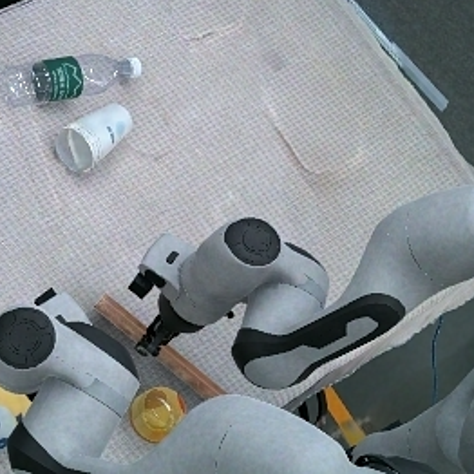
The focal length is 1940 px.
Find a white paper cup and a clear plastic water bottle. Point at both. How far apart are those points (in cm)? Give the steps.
White paper cup: at (102, 125), depth ≈ 277.5 cm
Clear plastic water bottle: at (62, 75), depth ≈ 279.2 cm
Gap across the image ≈ 9.3 cm
Depth gap = 279.2 - 277.5 = 1.7 cm
Total distance = sqrt(gap across the image^2 + depth gap^2) = sqrt(9.3^2 + 1.7^2) = 9.5 cm
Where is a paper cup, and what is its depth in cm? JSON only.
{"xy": [69, 142], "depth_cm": 280.8}
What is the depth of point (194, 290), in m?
2.476
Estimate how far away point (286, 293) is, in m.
2.426
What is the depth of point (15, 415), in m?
2.499
